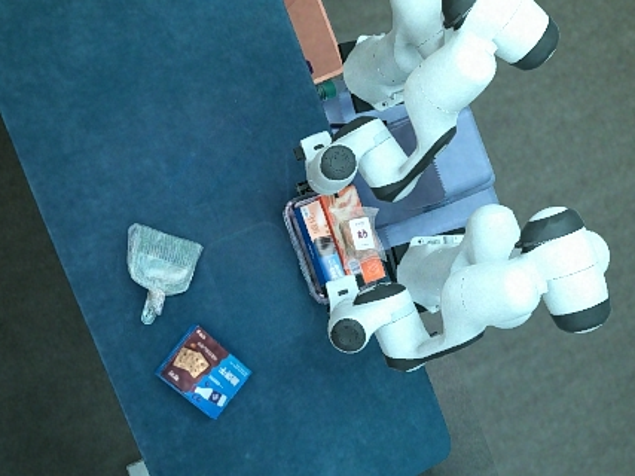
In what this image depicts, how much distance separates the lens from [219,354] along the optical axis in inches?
76.48

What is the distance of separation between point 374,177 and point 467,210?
3.071ft

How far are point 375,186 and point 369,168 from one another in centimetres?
3.9

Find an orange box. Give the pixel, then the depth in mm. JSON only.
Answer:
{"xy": [344, 201], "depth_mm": 2056}

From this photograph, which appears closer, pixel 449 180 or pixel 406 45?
pixel 406 45

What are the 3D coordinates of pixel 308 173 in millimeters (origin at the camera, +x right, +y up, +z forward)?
(-18, 134, 1866)

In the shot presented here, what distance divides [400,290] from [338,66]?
95.0cm

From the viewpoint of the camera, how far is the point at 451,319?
5.295ft

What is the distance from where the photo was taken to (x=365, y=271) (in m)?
2.058

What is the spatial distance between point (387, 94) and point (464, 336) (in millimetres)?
698

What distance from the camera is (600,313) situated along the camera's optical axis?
150.7cm

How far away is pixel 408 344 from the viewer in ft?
5.796

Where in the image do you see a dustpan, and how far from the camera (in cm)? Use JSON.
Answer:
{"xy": [156, 258], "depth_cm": 193.0}

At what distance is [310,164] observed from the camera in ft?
6.123

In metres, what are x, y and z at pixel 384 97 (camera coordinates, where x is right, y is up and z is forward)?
(0.156, 0.328, 2.113)

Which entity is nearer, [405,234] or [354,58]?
[354,58]

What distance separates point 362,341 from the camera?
1.741m

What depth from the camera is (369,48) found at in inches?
81.45

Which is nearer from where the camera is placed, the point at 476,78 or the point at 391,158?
the point at 476,78
